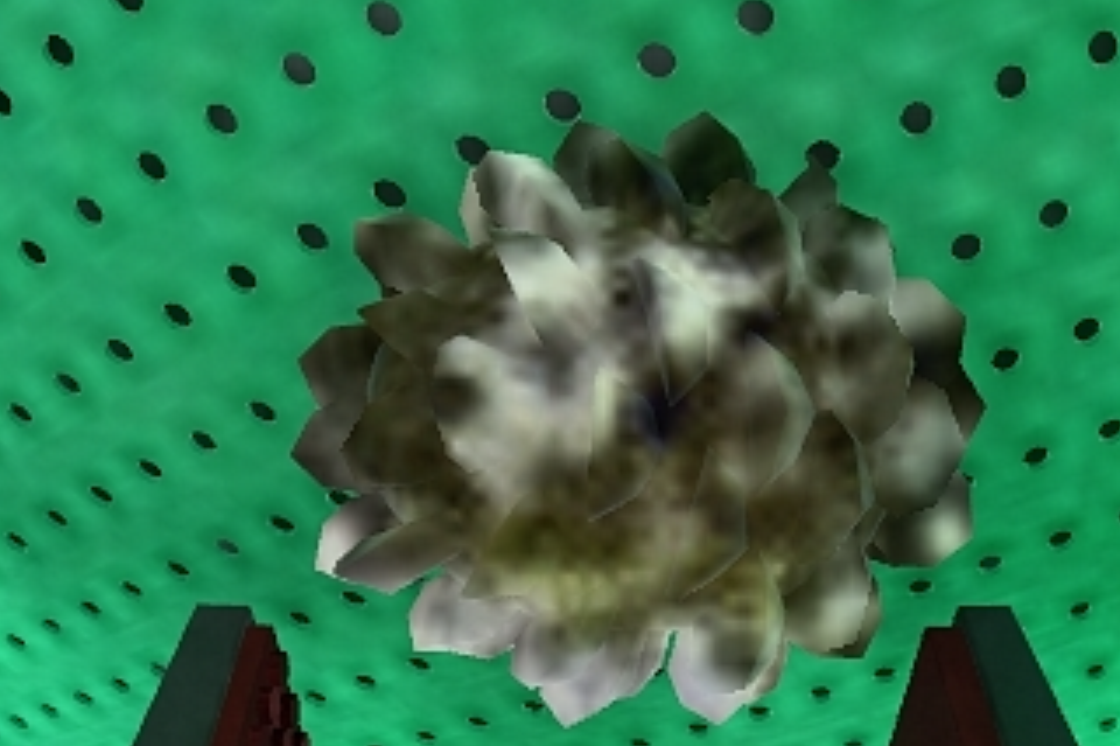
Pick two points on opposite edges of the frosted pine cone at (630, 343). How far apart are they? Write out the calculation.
Actual size: about 3.5 cm
Edge pixels: (613, 130), (658, 668)
Apparent size = sqrt((658 - 613)^2 + (668 - 130)^2) = 540 px
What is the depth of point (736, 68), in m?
0.07
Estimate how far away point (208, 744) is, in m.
0.07
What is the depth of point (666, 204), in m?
0.06
